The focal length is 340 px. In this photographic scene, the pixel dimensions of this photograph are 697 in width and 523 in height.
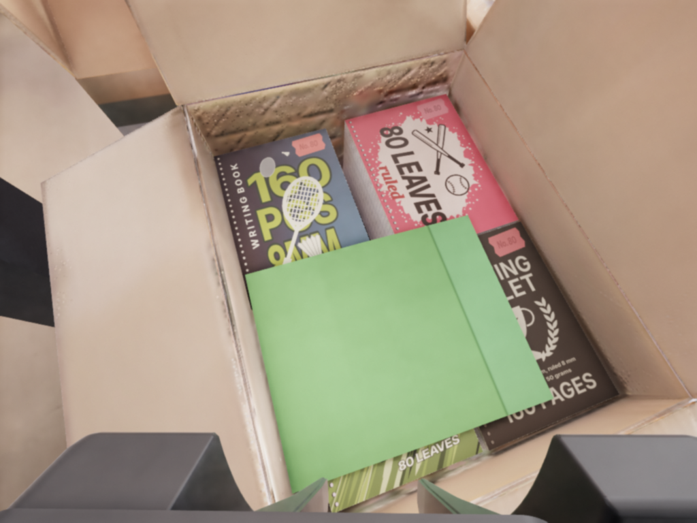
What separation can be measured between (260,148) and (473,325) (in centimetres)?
32.4

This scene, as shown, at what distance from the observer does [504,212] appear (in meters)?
0.406

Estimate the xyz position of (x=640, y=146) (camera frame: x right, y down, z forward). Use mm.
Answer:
(237, -93, 279)

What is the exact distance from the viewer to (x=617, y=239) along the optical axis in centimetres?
30.5

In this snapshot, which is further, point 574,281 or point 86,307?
point 574,281

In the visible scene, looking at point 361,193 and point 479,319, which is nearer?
point 479,319

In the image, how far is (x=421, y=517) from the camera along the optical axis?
0.111 ft

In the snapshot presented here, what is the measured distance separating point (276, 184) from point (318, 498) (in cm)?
35.2

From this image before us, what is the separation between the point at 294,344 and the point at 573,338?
0.287 m

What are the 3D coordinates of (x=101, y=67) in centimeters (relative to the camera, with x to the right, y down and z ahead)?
(-27.0, -21.3, 37.6)

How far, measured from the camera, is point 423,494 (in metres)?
0.124

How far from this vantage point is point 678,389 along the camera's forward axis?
28.7cm

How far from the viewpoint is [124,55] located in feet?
1.234

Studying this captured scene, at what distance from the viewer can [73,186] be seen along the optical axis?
0.355 meters

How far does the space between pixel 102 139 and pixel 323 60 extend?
1184 mm

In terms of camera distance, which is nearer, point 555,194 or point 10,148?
point 555,194

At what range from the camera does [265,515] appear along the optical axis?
0.034 m
